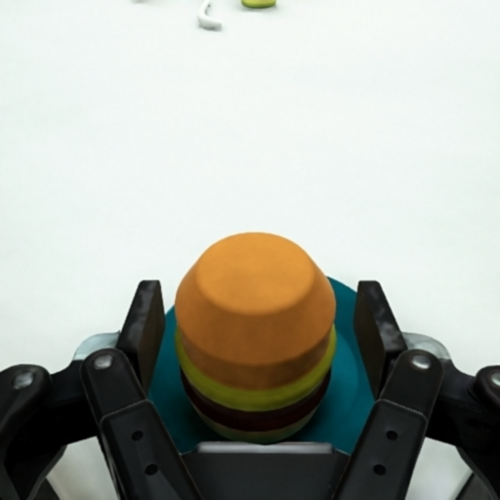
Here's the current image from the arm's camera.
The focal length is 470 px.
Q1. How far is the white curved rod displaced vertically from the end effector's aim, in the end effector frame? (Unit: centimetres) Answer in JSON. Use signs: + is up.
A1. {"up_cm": 5.8}

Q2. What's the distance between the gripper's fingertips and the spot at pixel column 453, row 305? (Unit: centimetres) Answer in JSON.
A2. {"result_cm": 9.7}

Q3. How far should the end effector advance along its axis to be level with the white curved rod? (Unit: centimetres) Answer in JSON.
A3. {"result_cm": 43.6}

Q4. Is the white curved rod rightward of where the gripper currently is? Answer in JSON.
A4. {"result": false}

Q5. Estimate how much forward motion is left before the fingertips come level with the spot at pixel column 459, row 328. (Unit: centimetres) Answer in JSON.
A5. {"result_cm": 1.4}

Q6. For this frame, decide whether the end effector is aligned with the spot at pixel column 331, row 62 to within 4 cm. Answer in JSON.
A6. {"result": false}

